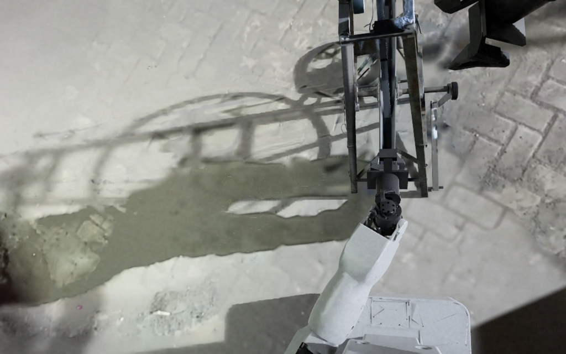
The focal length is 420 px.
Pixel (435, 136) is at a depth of 1.7m.
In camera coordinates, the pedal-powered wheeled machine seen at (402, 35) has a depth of 0.9m.
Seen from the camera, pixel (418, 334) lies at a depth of 1.4m.
